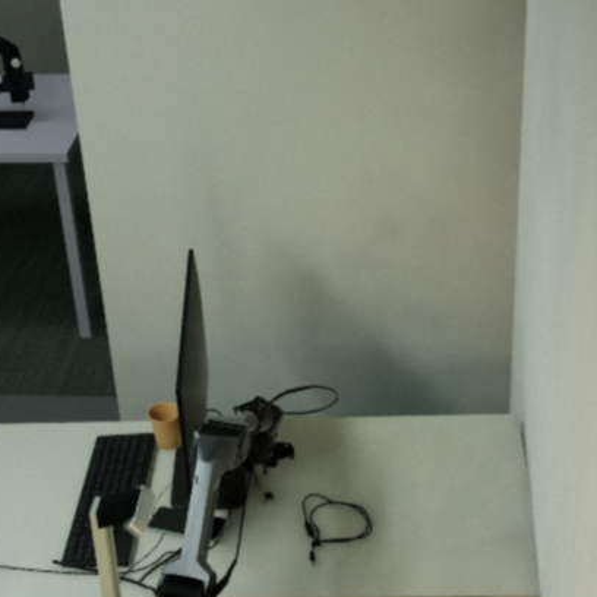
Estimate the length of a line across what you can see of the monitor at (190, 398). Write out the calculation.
Real size ≈ 49.7 cm
Edges: (185, 510), (197, 278)
Size in pixels = √((197 - 185)² + (510 - 278)²) = 232 px
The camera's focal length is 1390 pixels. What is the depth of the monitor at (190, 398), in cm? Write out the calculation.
Distance = focal length · real size / size in pixels = 1390 · 49.7 / 232 = 297.8 cm
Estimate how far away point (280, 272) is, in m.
3.507
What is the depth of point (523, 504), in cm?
288.2
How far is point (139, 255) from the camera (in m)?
3.527
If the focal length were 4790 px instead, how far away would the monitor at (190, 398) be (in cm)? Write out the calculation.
Distance = focal length · real size / size in pixels = 4790 · 49.7 / 232 = 1026.1 cm
